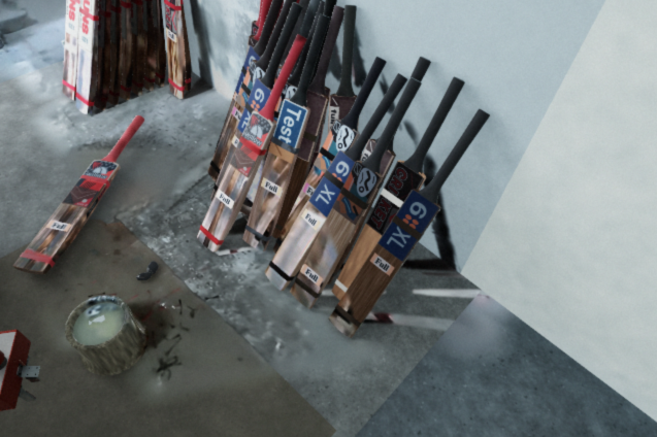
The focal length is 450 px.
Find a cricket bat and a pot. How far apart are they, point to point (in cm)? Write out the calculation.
Cricket bat: at (87, 198), depth ≈ 178.1 cm
Pot: at (127, 331), depth ≈ 135.8 cm
Difference in the image plane ≈ 55.2 cm
Depth difference = 178.1 - 135.8 = 42.3 cm
Distance = √(difference in the image plane² + depth difference²) = √(55.2² + 42.3²) = 69.5 cm
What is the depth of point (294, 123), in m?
1.54
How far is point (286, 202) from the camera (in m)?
1.72
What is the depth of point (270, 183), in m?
1.65
